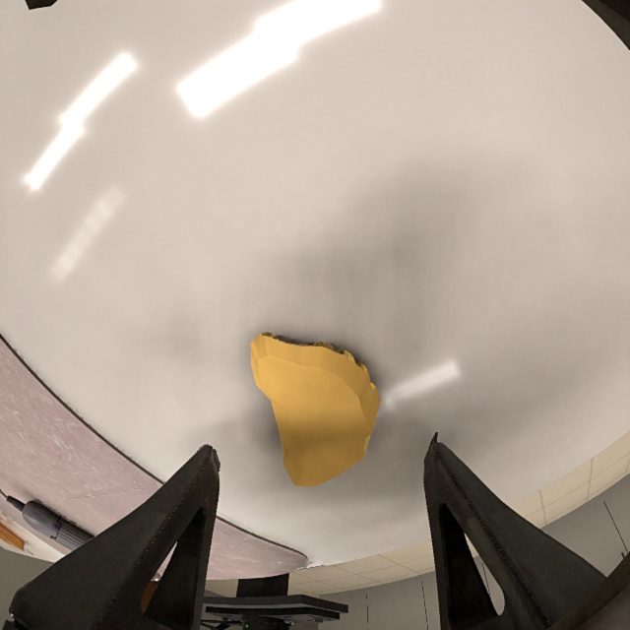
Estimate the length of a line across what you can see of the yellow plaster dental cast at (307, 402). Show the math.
True span ≈ 3.4 cm
Edge pixels: (274, 414), (370, 381)
Span in pixels = sqrt((370 - 274)^2 + (414 - 381)^2) = 102 px
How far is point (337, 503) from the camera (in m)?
0.152
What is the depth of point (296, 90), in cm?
6.7
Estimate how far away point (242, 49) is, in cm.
6.1
